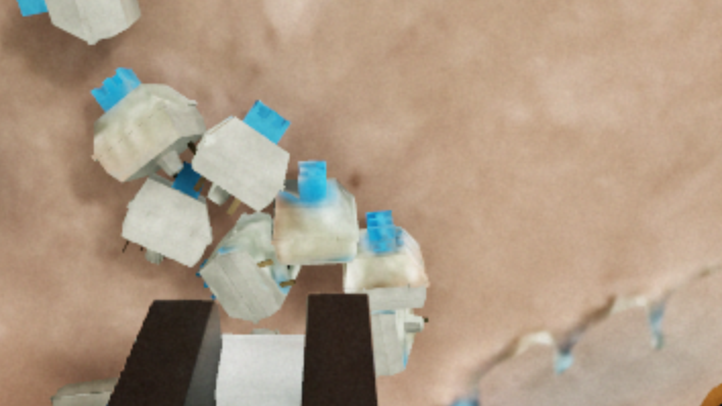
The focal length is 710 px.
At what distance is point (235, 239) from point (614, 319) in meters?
0.08

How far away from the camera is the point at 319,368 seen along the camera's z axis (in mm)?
63

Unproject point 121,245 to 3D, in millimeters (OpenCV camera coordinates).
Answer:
(-46, 8, 132)

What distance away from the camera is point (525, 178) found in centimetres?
13.2

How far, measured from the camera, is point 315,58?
0.396 ft

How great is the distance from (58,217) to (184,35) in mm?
42

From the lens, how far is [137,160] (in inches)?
4.33

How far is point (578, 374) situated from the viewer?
15.0 centimetres

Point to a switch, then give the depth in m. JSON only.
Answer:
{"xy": [262, 282], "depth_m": 0.120}

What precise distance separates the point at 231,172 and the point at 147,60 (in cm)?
2.5

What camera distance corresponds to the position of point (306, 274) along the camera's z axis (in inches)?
5.38

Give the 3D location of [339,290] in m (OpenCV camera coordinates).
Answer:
(-0.004, 0.017, 0.139)

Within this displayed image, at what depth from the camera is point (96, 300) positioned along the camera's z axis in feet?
0.45

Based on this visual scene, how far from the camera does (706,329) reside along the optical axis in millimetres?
147
